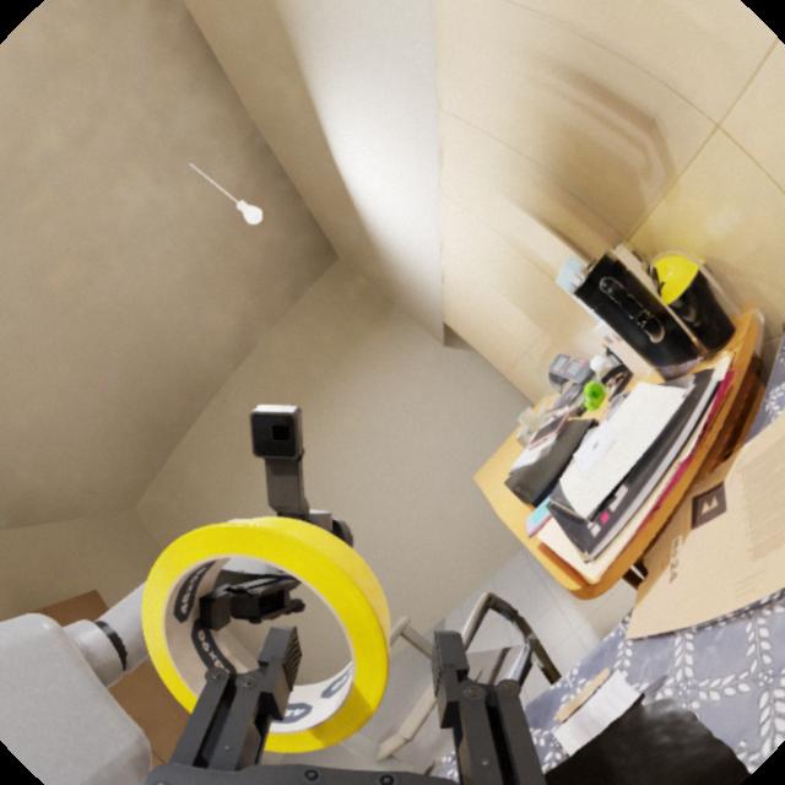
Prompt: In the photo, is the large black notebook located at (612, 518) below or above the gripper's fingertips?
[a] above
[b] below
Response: a

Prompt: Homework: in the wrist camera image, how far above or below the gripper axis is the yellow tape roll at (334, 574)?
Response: Up 1.9 centimeters

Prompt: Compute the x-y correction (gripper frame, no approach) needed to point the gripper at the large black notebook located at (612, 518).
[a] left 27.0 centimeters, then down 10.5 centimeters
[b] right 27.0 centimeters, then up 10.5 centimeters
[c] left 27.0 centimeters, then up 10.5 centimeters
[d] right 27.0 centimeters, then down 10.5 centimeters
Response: d

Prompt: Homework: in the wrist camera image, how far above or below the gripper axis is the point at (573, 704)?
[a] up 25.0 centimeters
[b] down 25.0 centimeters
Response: b

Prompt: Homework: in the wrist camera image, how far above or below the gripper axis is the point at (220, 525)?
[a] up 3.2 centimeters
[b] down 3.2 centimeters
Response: a

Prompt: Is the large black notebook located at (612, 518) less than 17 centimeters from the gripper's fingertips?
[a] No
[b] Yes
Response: a

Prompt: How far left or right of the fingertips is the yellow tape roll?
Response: Left 1.1 centimeters

